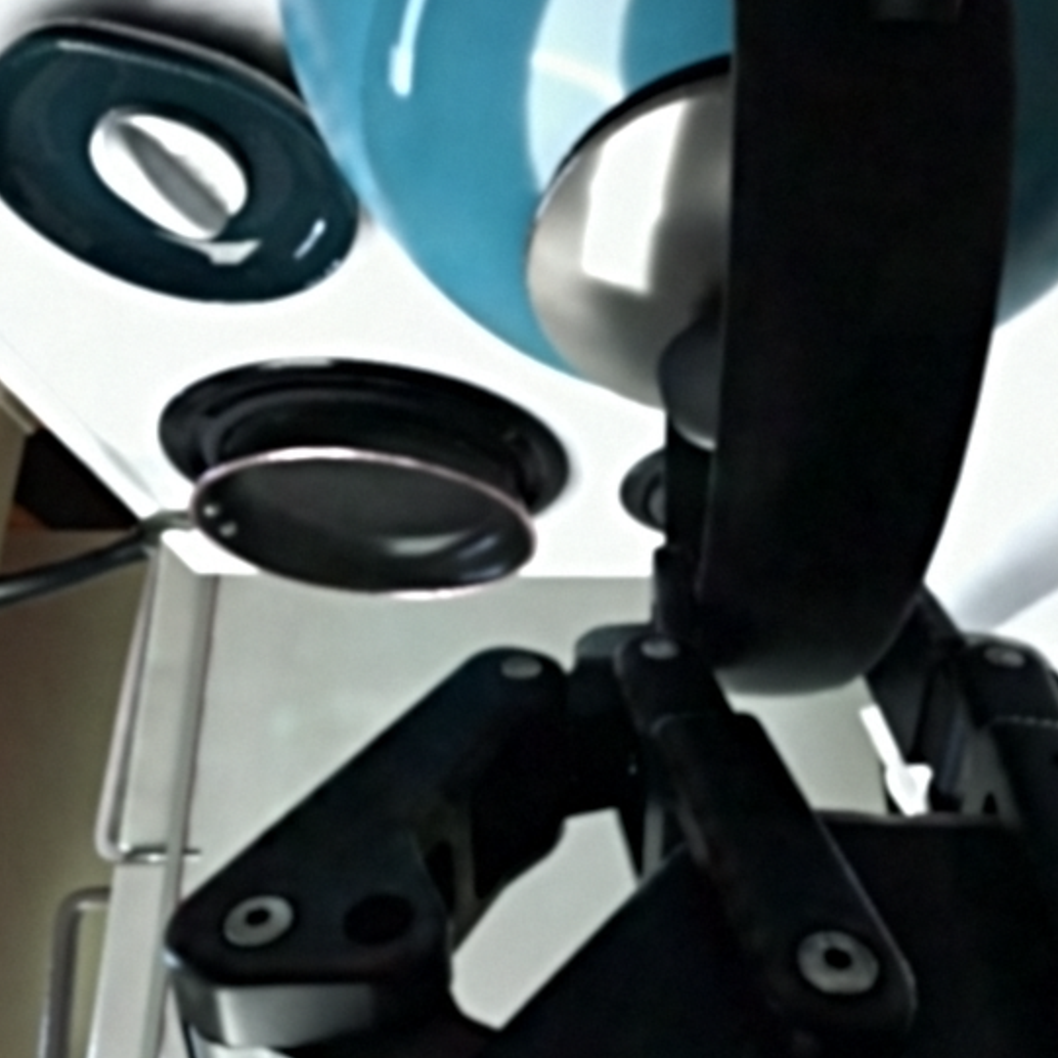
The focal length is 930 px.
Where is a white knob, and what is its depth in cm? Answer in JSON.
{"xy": [186, 153], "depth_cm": 32.6}
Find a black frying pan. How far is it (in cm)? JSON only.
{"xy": [351, 485], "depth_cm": 58.0}
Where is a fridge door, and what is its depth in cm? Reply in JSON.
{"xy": [165, 656], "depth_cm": 93.9}
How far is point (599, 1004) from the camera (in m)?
0.075
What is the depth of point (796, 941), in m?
0.071
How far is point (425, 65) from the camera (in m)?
0.159
